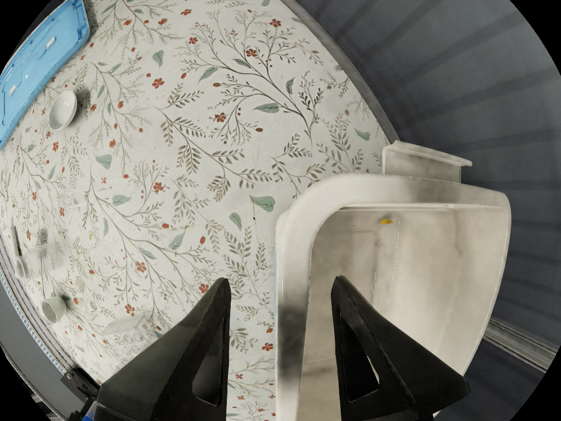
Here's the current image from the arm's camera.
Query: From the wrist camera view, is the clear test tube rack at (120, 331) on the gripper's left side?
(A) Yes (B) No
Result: (A) Yes
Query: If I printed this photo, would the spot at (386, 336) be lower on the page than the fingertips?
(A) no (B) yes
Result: (B) yes
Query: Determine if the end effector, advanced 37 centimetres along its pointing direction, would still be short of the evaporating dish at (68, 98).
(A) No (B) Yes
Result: (A) No
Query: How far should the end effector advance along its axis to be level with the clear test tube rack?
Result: 1.4 centimetres
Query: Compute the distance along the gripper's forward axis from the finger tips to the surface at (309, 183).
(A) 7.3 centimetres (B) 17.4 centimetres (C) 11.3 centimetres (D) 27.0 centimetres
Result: (B) 17.4 centimetres
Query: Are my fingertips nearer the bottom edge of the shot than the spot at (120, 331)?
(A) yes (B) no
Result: (B) no
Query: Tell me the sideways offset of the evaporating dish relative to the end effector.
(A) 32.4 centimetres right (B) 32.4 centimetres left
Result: (B) 32.4 centimetres left
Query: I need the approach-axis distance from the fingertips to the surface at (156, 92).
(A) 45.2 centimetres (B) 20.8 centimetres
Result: (B) 20.8 centimetres
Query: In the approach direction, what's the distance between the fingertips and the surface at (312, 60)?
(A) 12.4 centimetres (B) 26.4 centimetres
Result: (B) 26.4 centimetres
